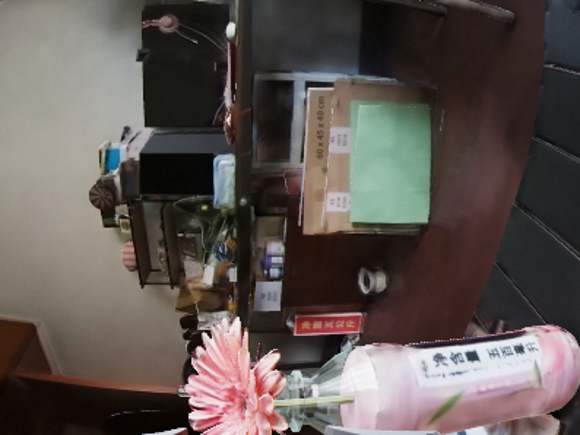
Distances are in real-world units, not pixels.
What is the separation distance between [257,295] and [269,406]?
1.75 meters

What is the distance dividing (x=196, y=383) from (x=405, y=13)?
170.4 cm

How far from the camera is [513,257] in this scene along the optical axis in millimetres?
302

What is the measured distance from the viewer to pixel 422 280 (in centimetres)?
144.6

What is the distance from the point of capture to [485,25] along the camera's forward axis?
3.175 ft

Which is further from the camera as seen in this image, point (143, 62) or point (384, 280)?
point (384, 280)

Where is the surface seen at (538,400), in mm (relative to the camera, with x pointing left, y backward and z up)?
(-157, -197, -111)

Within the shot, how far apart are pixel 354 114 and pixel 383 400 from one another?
123.1 cm

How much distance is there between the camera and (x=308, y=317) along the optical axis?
2.04 metres

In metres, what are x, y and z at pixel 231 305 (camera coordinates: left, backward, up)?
(0.281, -1.897, -0.433)

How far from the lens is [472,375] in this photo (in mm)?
195

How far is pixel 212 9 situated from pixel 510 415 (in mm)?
1709

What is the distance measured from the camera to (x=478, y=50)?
1026 mm

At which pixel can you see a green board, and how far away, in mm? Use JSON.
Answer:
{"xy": [401, 178], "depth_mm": 1343}

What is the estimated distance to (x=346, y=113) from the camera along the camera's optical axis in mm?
1314

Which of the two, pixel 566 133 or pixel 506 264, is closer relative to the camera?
pixel 566 133

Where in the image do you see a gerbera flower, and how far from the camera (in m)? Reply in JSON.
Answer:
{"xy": [208, 402], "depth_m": 0.212}

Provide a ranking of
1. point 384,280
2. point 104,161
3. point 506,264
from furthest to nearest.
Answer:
point 384,280 > point 104,161 > point 506,264

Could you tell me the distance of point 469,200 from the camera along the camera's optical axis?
3.732 ft
